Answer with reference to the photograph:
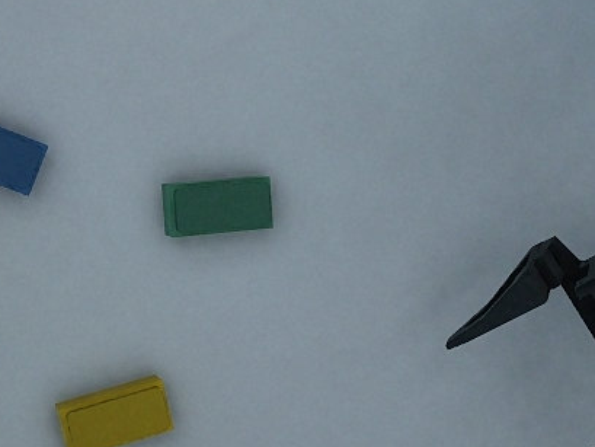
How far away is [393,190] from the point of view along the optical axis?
951 millimetres

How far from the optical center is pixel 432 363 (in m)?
0.967

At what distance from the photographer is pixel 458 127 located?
962mm

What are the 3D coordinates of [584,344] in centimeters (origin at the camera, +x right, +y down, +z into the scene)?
(19.2, 8.0, 100.0)

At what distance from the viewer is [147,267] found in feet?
2.968

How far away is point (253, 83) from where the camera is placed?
917 mm

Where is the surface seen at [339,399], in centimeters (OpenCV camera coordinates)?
(2.7, 11.2, 94.9)

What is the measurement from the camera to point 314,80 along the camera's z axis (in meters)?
0.929

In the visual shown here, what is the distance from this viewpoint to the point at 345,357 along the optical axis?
948 millimetres

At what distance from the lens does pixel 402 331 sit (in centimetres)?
95.9

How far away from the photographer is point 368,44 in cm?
93.9
